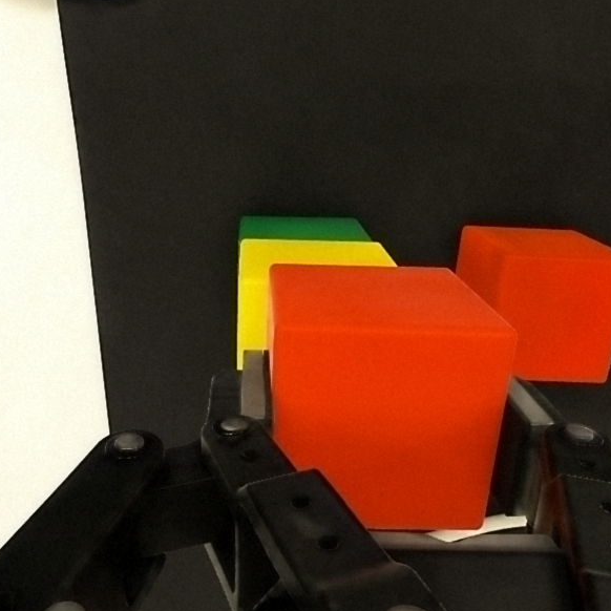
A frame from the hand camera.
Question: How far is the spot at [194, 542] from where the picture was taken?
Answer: The spot at [194, 542] sits about 11.2 centimetres away.

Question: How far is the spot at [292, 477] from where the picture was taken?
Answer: The spot at [292, 477] sits about 9.4 centimetres away.

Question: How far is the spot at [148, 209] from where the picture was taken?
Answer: The spot at [148, 209] sits about 27.0 centimetres away.

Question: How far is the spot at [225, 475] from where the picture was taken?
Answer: The spot at [225, 475] sits about 10.2 centimetres away.

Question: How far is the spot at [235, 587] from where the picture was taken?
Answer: The spot at [235, 587] sits about 10.3 centimetres away.

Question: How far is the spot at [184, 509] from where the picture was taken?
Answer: The spot at [184, 509] sits about 10.9 centimetres away.

